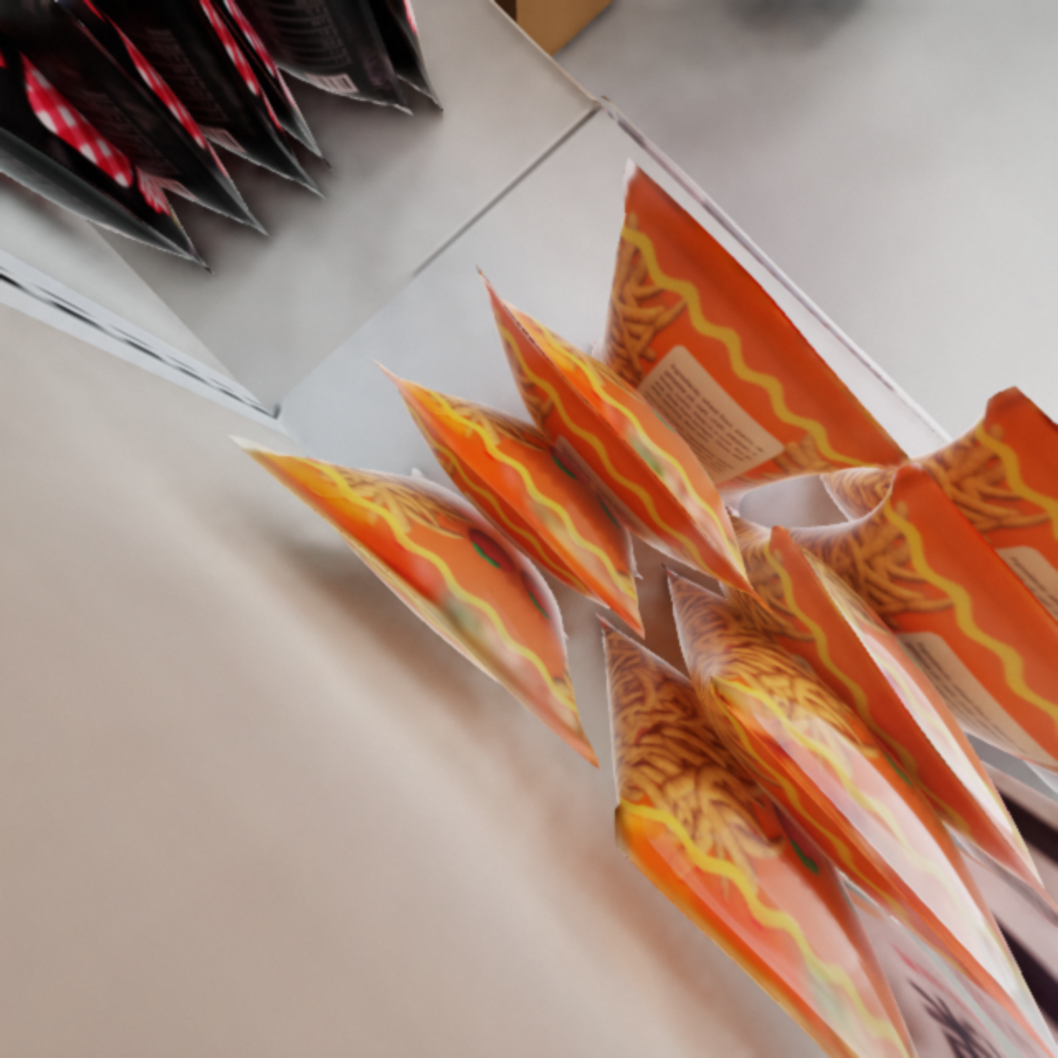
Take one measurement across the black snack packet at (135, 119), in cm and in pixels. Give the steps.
Actual size ≈ 4.5 cm
Edge pixels: (112, 143), (168, 87)
Apparent size = √((168 - 112)² + (143 - 87)²) = 79 px
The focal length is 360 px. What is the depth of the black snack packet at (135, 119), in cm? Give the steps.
Distance from the camera = focal length · actual size / apparent size = 360 · 4.5 / 79 = 20.5 cm
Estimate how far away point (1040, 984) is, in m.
0.13
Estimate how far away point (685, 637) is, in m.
0.18
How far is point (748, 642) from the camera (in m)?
0.15
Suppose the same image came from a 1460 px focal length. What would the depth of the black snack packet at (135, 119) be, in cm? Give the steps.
Distance from the camera = focal length · actual size / apparent size = 1460 · 4.5 / 79 = 83.2 cm
